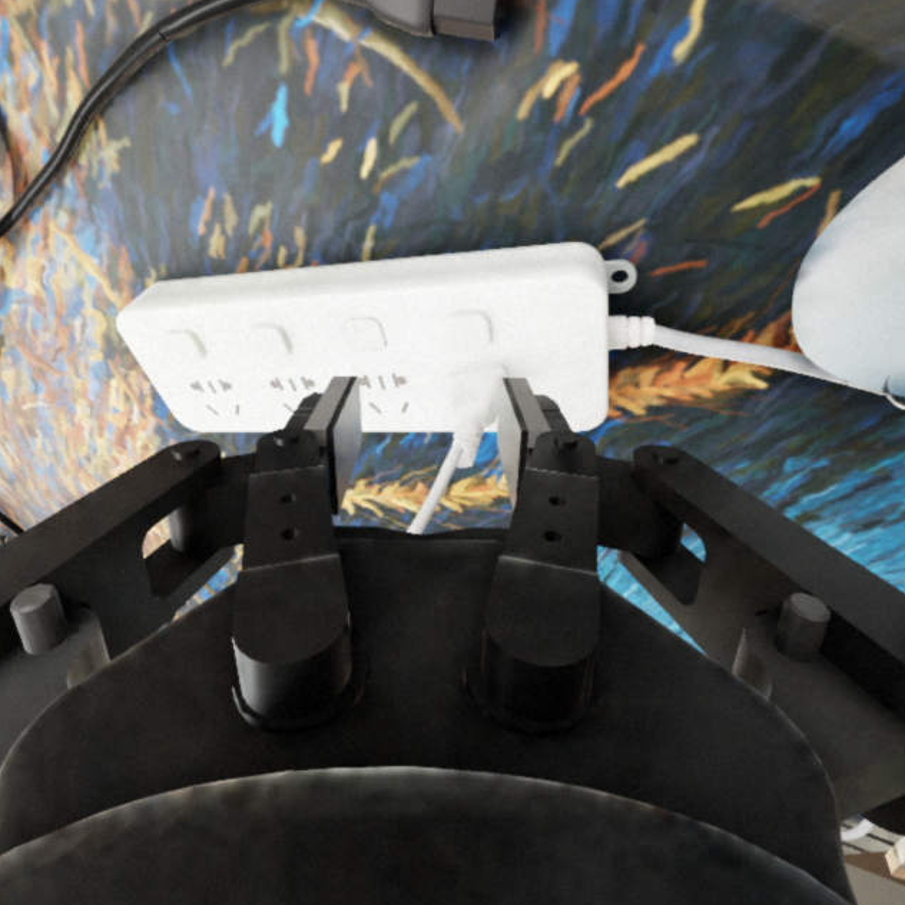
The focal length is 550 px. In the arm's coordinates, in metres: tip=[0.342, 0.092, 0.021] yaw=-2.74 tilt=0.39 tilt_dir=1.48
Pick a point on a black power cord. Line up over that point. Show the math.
Black power cord: pixel (199, 15)
Going straight down, the gripper lands at: (462, 304)
Offset right in the picture ≈ -0.086 m
Offset up in the picture ≈ 0.083 m
Picture right, in the arm's axes = (cos(yaw), sin(yaw)) = (cos(-2.74), sin(-2.74)) = (-0.920, -0.391)
Picture up, in the arm's axes = (-sin(yaw), cos(yaw)) = (0.391, -0.920)
Move = offset right × picture right + offset up × picture up = -0.086 × (-0.920, -0.391) + 0.083 × (0.391, -0.920) = (0.112, -0.043) m
New position = tip + move = (0.342, 0.092) + (0.112, -0.043) = (0.454, 0.049) m
Length of the move = √(0.112² + (-0.043)²) = 0.120 m
Lined up before the move (within 0.02 m)? 0.120 ≥ 0.02, so no
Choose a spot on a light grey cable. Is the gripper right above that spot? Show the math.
Light grey cable: pixel (456, 453)
Going straight down, the gripper lands at: (462, 304)
Offset right in the picture ≈ 0.007 m
Offset up in the picture ≈ -0.028 m
Picture right, in the arm's axes = (cos(yaw), sin(yaw)) = (cos(-2.74), sin(-2.74)) = (-0.920, -0.391)
Picture up, in the arm's axes = (-sin(yaw), cos(yaw)) = (0.391, -0.920)
Move = offset right × picture right + offset up × picture up = 0.007 × (-0.920, -0.391) + (-0.028) × (0.391, -0.920) = (-0.017, 0.023) m
New position = tip + move = (0.342, 0.092) + (-0.017, 0.023) = (0.325, 0.115) m
Length of the move = √((-0.017)² + 0.023²) = 0.029 m
Lined up (within 0.02 m)? 0.029 ≥ 0.02, so no
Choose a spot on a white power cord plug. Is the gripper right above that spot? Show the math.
White power cord plug: pixel (483, 388)
Going straight down, the gripper lands at: (462, 304)
Offset right in the picture ≈ 0.012 m
Offset up in the picture ≈ -0.027 m
Picture right, in the arm's axes = (cos(yaw), sin(yaw)) = (cos(-2.74), sin(-2.74)) = (-0.920, -0.391)
Picture up, in the arm's axes = (-sin(yaw), cos(yaw)) = (0.391, -0.920)
Move = offset right × picture right + offset up × picture up = 0.012 × (-0.920, -0.391) + (-0.027) × (0.391, -0.920) = (-0.022, 0.020) m
New position = tip + move = (0.342, 0.092) + (-0.022, 0.020) = (0.320, 0.112) m
Length of the move = √((-0.022)² + 0.020²) = 0.030 m
Lined up (within 0.02 m)? 0.030 ≥ 0.02, so no
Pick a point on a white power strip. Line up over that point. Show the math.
White power strip: pixel (205, 377)
Going straight down, the gripper lands at: (462, 304)
Offset right in the picture ≈ -0.116 m
Offset up in the picture ≈ -0.054 m
Picture right, in the arm's axes = (cos(yaw), sin(yaw)) = (cos(-2.74), sin(-2.74)) = (-0.920, -0.391)
Picture up, in the arm's axes = (-sin(yaw), cos(yaw)) = (0.391, -0.920)
Move = offset right × picture right + offset up × picture up = -0.116 × (-0.920, -0.391) + (-0.054) × (0.391, -0.920) = (0.086, 0.095) m
New position = tip + move = (0.342, 0.092) + (0.086, 0.095) = (0.428, 0.187) m
Length of the move = √(0.086² + 0.095²) = 0.128 m
Lined up before the move (within 0.02 m)? 0.128 ≥ 0.02, so no
